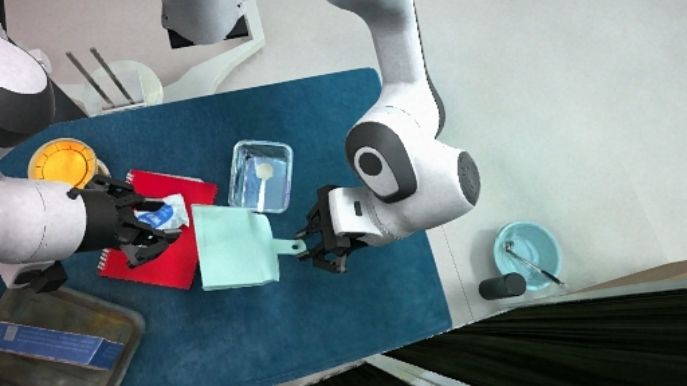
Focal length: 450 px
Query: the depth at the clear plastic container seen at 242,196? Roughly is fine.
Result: About 90 centimetres from the camera.
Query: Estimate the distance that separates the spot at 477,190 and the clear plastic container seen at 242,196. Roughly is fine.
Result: Estimated: 51 centimetres.
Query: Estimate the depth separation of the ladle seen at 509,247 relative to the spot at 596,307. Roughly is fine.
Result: Just about 70 centimetres.
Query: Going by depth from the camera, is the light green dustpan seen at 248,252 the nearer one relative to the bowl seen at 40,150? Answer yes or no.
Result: Yes.
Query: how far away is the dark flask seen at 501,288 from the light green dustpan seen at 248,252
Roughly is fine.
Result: About 103 centimetres, straight-line.
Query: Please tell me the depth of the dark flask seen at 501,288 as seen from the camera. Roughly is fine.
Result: The camera is 145 centimetres from the dark flask seen at 501,288.
